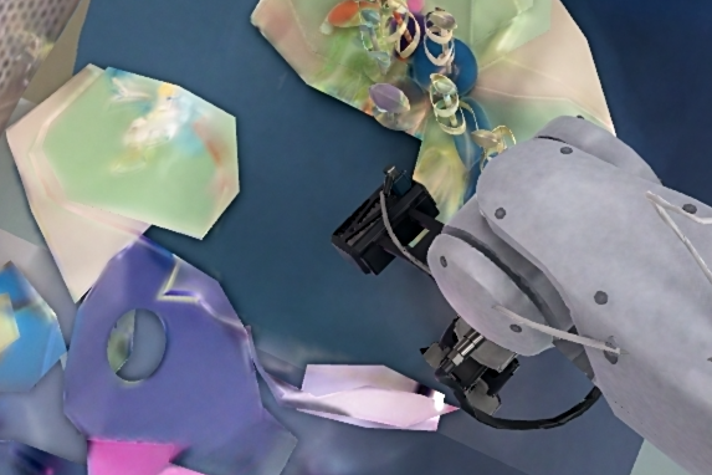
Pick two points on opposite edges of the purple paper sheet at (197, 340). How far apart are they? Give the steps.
Physical span ≈ 12.8 cm
Opposite edges: (166, 445), (216, 281)
Span in pixels = √((216 - 166)² + (445 - 281)²) = 171 px
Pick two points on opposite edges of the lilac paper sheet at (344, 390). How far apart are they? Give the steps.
Physical span ≈ 4.1 cm
Opposite edges: (336, 420), (352, 365)
Span in pixels = √((352 - 336)² + (420 - 365)²) = 57 px
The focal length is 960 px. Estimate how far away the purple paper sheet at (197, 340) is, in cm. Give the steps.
Depth = focal length × physical span / span in pixels = 960 × 12.8 / 171 = 71.9 cm
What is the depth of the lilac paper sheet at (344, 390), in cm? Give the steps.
Depth = focal length × physical span / span in pixels = 960 × 4.1 / 57 = 69.1 cm
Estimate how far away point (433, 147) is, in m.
0.750
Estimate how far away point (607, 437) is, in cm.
67.0
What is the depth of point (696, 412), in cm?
34.7
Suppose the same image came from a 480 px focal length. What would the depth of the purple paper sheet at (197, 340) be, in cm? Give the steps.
Depth = focal length × physical span / span in pixels = 480 × 12.8 / 171 = 35.9 cm
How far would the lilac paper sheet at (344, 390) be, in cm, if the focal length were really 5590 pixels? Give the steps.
Depth = focal length × physical span / span in pixels = 5590 × 4.1 / 57 = 402.1 cm
